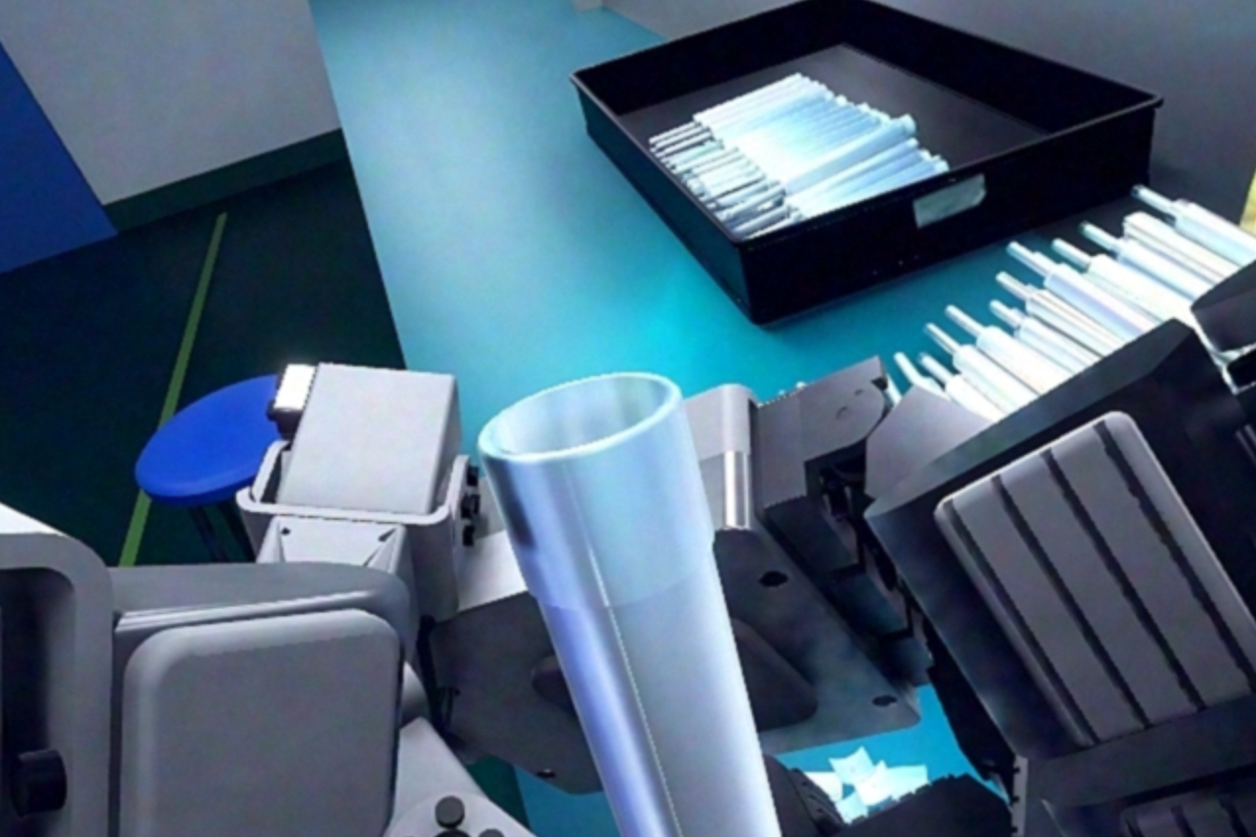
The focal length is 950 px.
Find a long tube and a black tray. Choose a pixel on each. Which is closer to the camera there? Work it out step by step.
Long tube: at (623, 485), depth ~ 7.0 cm
Black tray: at (1010, 182), depth ~ 64.6 cm
Compare the depths: 7.0 < 64.6
Answer: long tube
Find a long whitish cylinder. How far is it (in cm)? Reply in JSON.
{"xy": [1030, 367], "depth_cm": 48.9}
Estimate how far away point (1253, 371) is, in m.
0.07
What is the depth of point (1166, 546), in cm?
6.2
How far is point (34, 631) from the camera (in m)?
0.06
